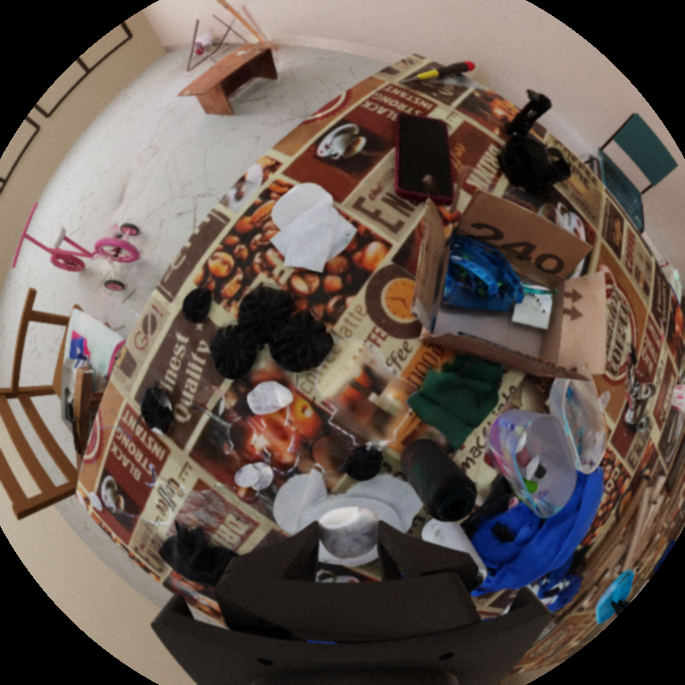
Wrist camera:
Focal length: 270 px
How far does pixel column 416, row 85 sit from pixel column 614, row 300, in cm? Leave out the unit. 49.0
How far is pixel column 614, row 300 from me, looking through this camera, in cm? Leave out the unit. 27.3
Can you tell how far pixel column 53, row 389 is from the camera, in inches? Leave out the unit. 31.7
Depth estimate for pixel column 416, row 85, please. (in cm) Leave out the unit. 29.6
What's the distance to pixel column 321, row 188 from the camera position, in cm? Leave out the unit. 28.0
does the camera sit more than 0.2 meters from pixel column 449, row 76 Yes
